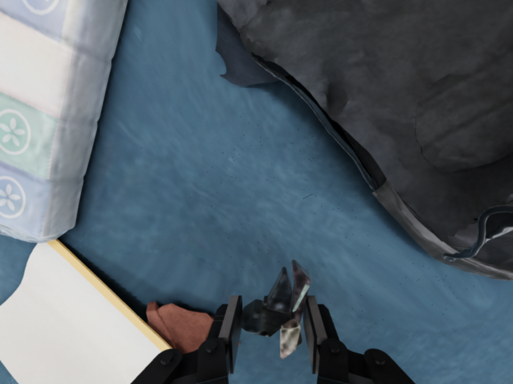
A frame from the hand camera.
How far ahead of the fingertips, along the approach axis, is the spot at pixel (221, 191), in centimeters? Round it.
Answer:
about 9 centimeters
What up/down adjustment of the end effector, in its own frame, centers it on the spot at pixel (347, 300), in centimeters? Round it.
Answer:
5 centimeters down
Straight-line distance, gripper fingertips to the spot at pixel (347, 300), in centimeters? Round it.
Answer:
about 13 centimeters
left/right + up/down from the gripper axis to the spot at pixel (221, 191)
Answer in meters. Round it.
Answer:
0.05 meters to the left, then 0.06 meters up
